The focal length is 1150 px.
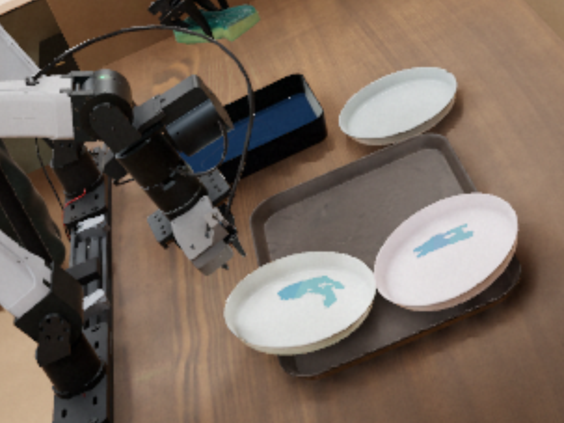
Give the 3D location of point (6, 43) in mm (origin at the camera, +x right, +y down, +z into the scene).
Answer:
(-403, -246, 1707)

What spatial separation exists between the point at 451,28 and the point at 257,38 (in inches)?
16.80

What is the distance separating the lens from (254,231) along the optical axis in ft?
5.137

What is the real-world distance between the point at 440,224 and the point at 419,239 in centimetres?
3.2

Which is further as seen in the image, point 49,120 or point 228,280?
point 228,280

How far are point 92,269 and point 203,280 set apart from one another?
0.177 m

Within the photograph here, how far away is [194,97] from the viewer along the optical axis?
4.105ft

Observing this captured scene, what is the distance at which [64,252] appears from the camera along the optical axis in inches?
129.72

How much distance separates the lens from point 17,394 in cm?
292.7

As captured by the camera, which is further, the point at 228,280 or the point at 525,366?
the point at 228,280

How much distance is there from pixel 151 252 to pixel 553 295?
64.0 centimetres

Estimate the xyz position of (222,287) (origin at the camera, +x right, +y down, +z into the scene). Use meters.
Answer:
(-0.078, 0.100, 1.524)

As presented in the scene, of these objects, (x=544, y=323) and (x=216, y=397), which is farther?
(x=216, y=397)

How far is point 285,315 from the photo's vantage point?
1377 mm

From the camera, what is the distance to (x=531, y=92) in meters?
1.614

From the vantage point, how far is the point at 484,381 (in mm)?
1191

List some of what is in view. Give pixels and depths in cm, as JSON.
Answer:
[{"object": "white dirty plate", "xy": [332, 286], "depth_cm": 140.8}]

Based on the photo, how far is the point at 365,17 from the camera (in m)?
2.036
